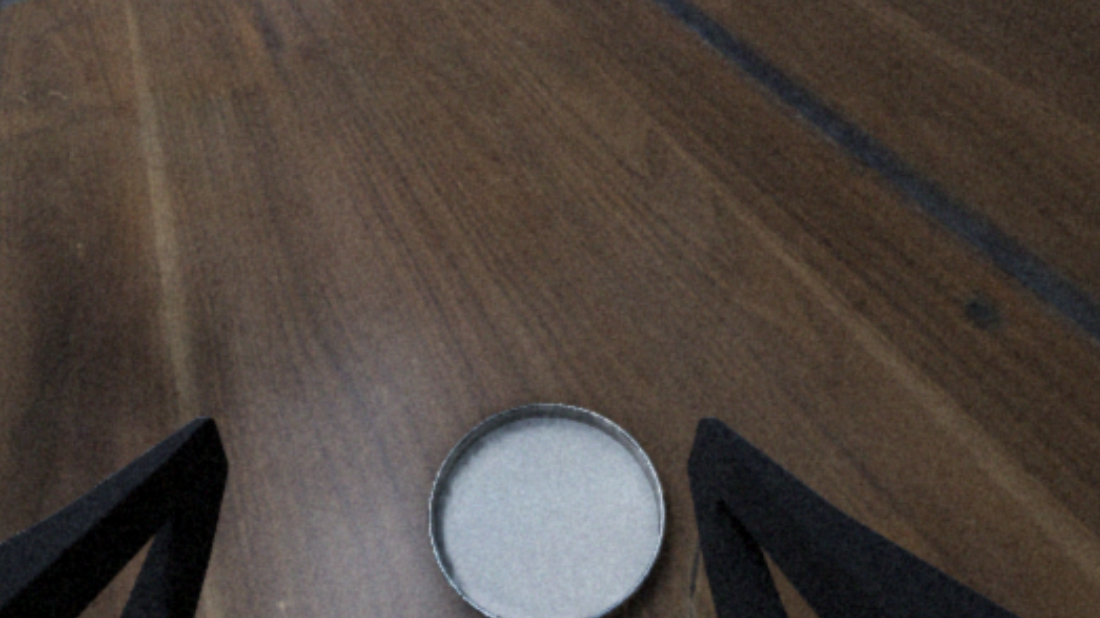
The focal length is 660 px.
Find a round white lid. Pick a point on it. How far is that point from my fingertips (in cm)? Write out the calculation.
Where the fingertips would meet: at (457, 440), depth ≈ 12.4 cm
Round white lid: at (520, 547), depth ≈ 23.9 cm
Ahead = object depth - fingertip depth = 23.9 - 12.4 = 11.5 cm
Right of the fingertips ≈ 2.0 cm
Down from the fingertips ≈ 6.0 cm
Total distance = sqrt(ahead^2 + right^2 + down^2) = sqrt(11.5^2 + 2.0^2 + 6.0^2) = 13.1 cm
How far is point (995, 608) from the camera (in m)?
0.069
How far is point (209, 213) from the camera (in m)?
0.378
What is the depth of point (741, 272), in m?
0.302
